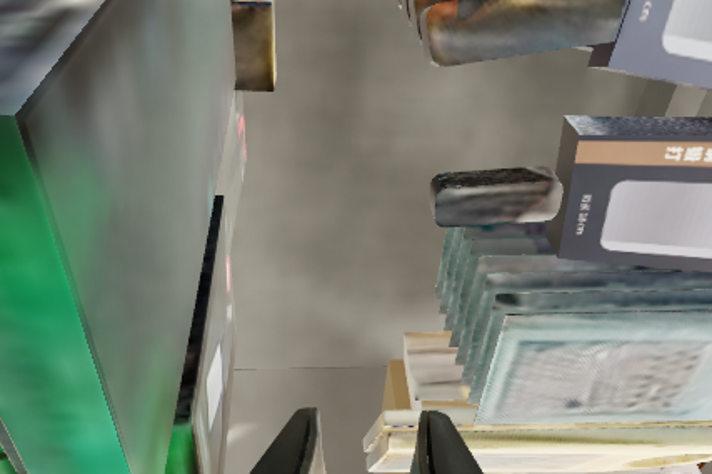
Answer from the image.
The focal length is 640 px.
<question>How far apart sideways are the gripper tips and the hanging teal packets seen at (x=686, y=342), and in what direction?
[A] 19 cm right [B] 19 cm left</question>
<answer>[A]</answer>
<question>You're trying to reach the flat hanging package seen at (x=599, y=453). Move left or right?
[A] right [B] left</question>
<answer>[A]</answer>
<question>How much more forward travel do the fingers need to be level with the flat hanging package seen at (x=599, y=453)?
[A] 6 cm [B] 13 cm [C] 27 cm [D] 3 cm</question>
<answer>[C]</answer>
